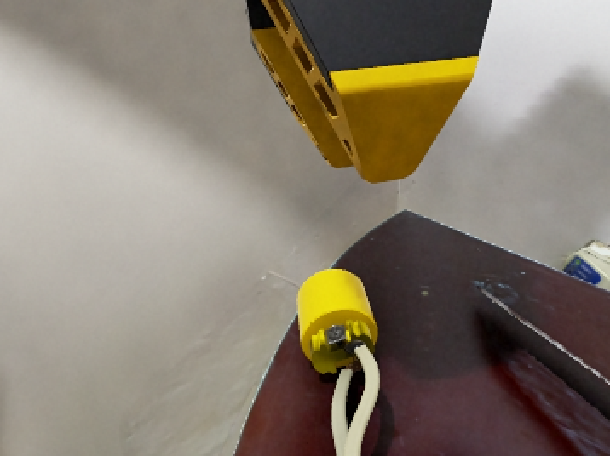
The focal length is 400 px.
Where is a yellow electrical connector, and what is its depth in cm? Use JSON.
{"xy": [343, 295], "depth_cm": 16.5}
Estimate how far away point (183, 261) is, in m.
0.519
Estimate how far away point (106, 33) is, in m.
0.392
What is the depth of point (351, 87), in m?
0.088
